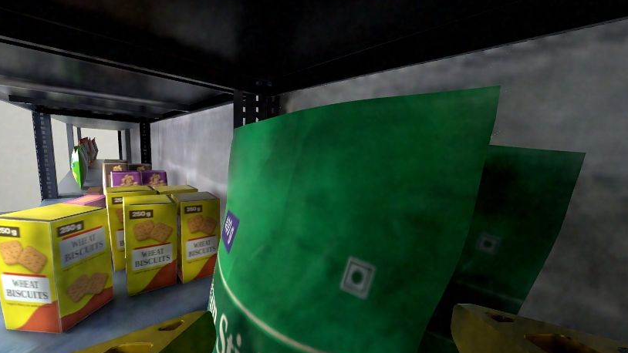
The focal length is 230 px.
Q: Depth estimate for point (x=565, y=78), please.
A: 6.4 inches
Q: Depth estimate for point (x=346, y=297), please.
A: 2.8 inches
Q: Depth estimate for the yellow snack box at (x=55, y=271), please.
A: 12.2 inches
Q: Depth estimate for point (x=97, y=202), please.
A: 28.1 inches
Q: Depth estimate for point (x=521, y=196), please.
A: 4.5 inches
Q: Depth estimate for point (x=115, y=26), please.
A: 8.6 inches
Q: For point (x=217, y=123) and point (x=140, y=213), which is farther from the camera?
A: point (x=217, y=123)
